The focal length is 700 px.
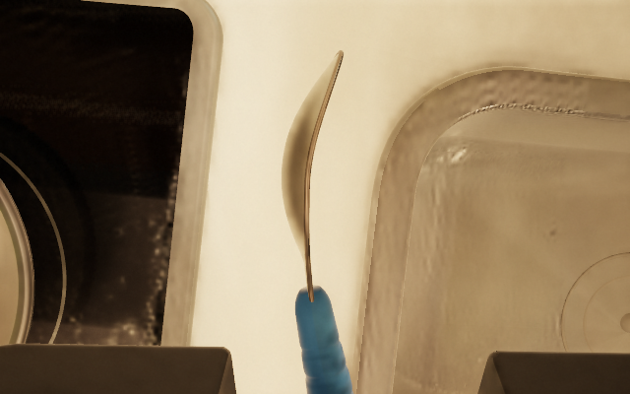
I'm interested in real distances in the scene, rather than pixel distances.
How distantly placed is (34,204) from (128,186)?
27mm

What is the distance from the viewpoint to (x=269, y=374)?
210mm

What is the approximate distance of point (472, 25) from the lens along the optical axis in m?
0.207

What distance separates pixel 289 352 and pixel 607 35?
135 mm

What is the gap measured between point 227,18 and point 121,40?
0.101 feet

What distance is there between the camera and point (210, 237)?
20.6 cm

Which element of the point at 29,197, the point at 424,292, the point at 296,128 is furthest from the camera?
the point at 424,292

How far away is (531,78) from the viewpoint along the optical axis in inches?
8.04

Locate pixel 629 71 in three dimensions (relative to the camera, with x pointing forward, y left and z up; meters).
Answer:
(0.211, -0.095, 0.038)

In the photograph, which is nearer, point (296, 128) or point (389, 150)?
point (296, 128)

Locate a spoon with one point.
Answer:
[315,342]

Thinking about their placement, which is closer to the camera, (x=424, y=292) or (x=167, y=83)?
(x=167, y=83)

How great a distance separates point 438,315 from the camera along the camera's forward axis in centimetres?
27.8

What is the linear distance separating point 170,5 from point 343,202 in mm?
75

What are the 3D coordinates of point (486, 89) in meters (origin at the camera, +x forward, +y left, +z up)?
(0.203, -0.050, 0.031)

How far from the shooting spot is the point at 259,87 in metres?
0.205

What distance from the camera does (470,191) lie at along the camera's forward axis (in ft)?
0.906

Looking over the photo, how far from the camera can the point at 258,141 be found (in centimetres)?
20.5
